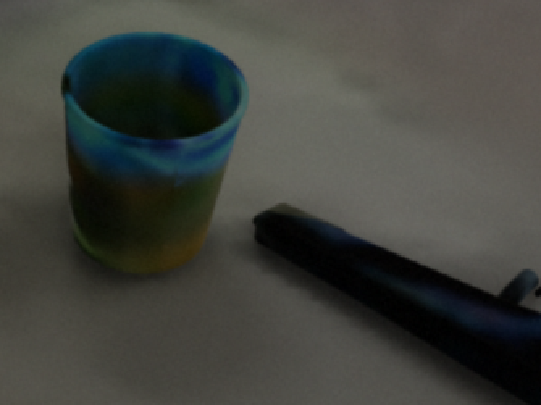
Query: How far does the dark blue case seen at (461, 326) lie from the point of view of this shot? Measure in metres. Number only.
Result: 1.165
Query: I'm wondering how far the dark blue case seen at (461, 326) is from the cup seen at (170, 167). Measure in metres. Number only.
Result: 0.130
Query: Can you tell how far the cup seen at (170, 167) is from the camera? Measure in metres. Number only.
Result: 1.151
